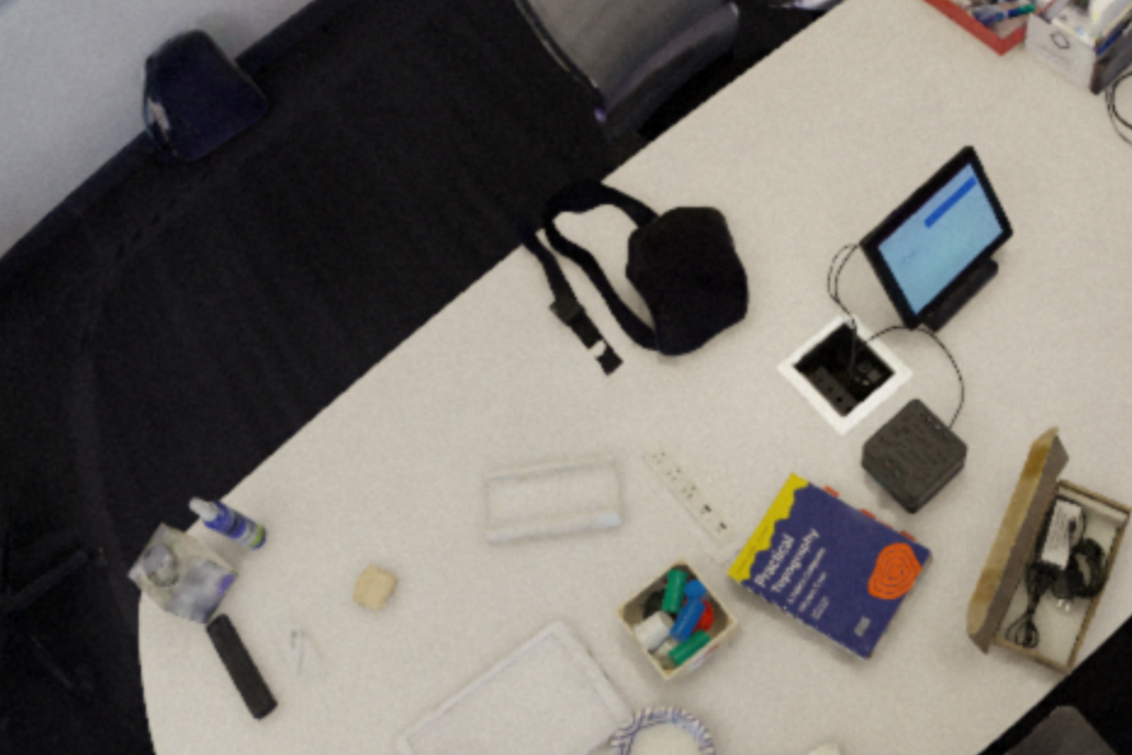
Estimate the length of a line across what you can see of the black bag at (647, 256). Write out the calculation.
Actual size: about 23.9 cm
Opposite edges: (601, 296), (707, 207)
Apparent size = sqrt((707 - 601)^2 + (296 - 207)^2) = 138 px
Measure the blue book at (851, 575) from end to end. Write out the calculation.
Actual size: about 24.5 cm
Opposite edges: (762, 520), (903, 608)
Apparent size = sqrt((903 - 762)^2 + (608 - 520)^2) = 166 px
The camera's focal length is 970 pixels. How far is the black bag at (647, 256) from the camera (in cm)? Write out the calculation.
Distance from the camera = focal length * actual size / apparent size = 970 * 23.9 / 138 = 168.0 cm
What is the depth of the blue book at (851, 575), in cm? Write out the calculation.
Distance from the camera = focal length * actual size / apparent size = 970 * 24.5 / 166 = 143.2 cm
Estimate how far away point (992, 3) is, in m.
1.75
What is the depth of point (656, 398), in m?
1.57
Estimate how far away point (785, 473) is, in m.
1.47
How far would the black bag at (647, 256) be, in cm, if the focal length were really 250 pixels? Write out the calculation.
Distance from the camera = focal length * actual size / apparent size = 250 * 23.9 / 138 = 43.3 cm
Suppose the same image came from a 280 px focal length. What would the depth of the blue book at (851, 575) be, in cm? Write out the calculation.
Distance from the camera = focal length * actual size / apparent size = 280 * 24.5 / 166 = 41.3 cm
